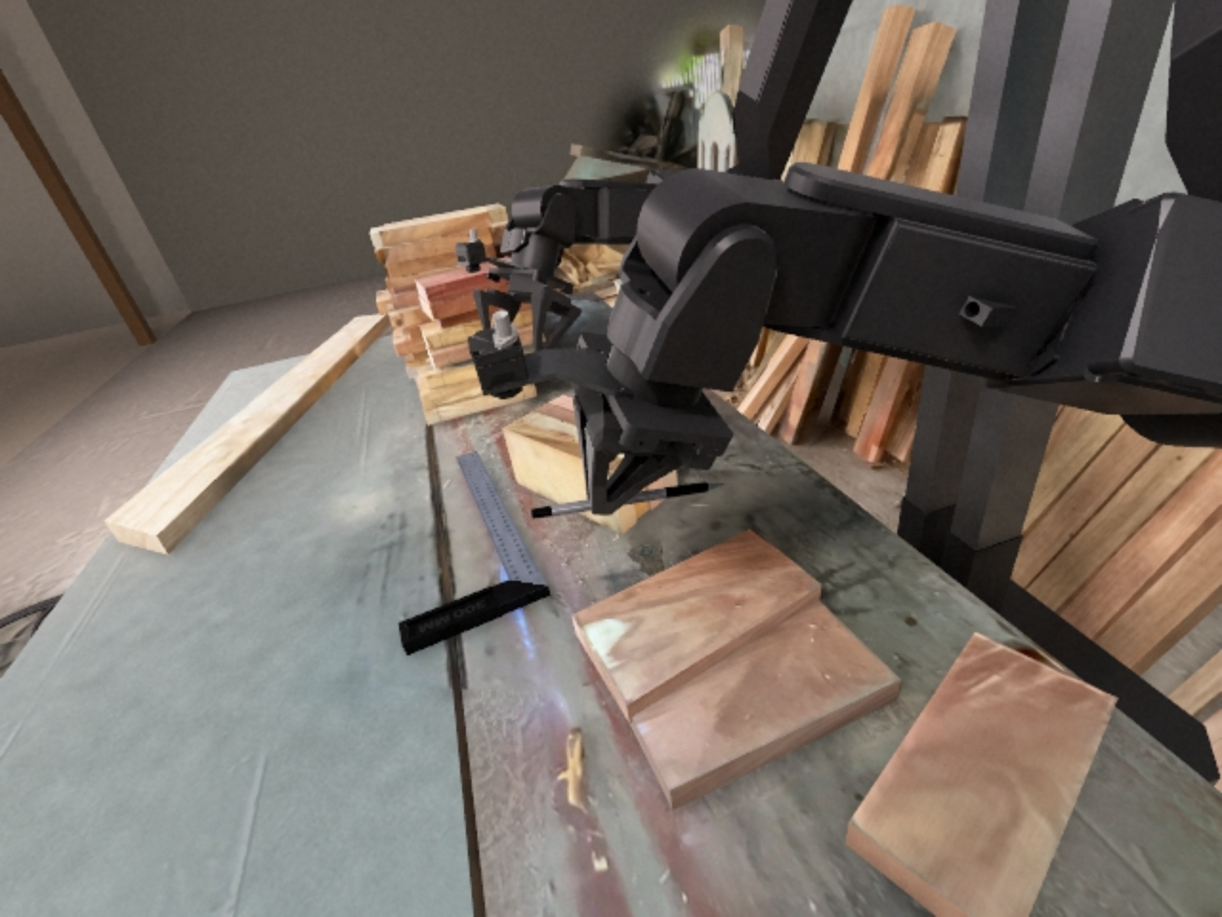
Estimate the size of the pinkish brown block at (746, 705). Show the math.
Real size: about 17.9 cm
Edge pixels: (646, 756), (866, 646)
Size in pixels = sqrt((866 - 646)^2 + (756 - 646)^2) = 246 px
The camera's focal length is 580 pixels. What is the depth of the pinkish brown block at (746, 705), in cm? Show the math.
Distance = focal length * real size / size in pixels = 580 * 17.9 / 246 = 42.2 cm
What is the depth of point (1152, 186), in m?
1.348
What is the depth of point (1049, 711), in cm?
36.9
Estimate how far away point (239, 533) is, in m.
0.721
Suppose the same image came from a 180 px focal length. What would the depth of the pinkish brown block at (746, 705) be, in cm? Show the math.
Distance = focal length * real size / size in pixels = 180 * 17.9 / 246 = 13.1 cm
